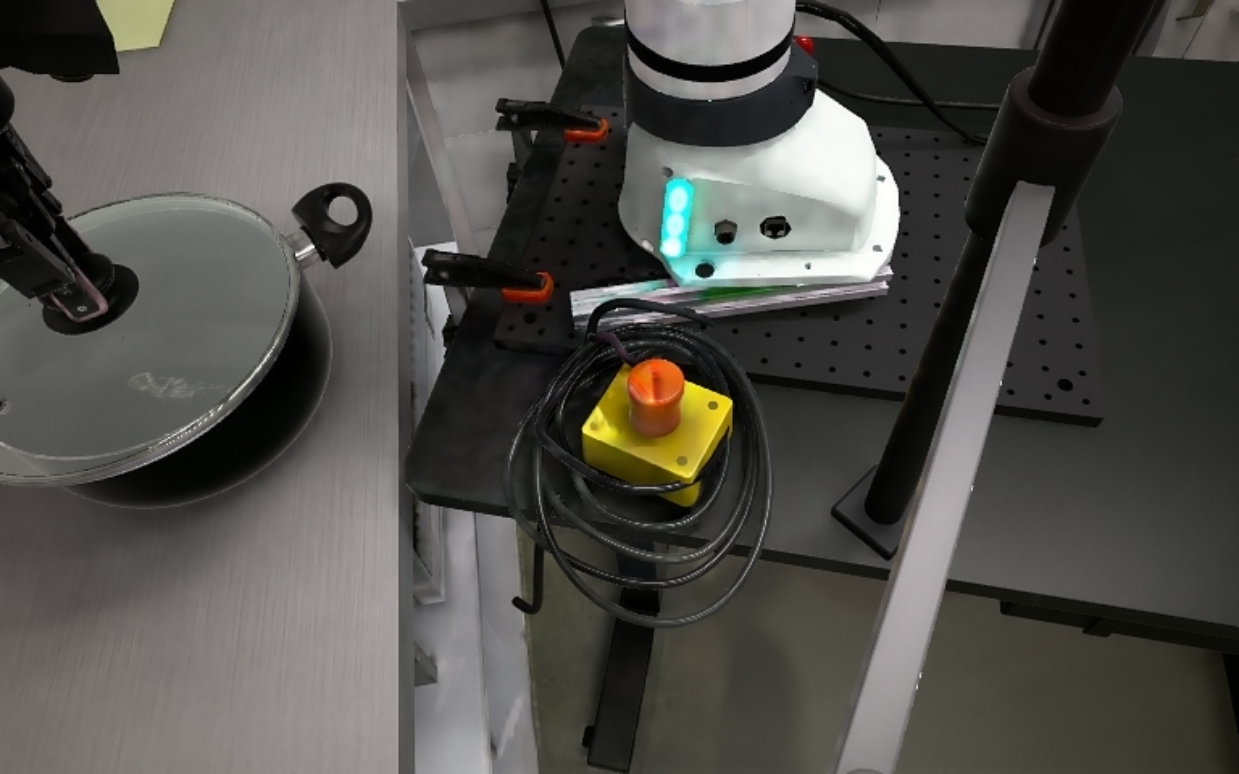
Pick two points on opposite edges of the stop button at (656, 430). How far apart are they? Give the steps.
True size: about 8.4 cm
Endpoints: (602, 397), (706, 461)
Apparent size = sqrt((706 - 602)^2 + (461 - 397)^2) = 122 px
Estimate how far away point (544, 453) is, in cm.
60.9
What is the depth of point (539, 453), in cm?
58.3
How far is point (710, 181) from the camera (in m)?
0.575
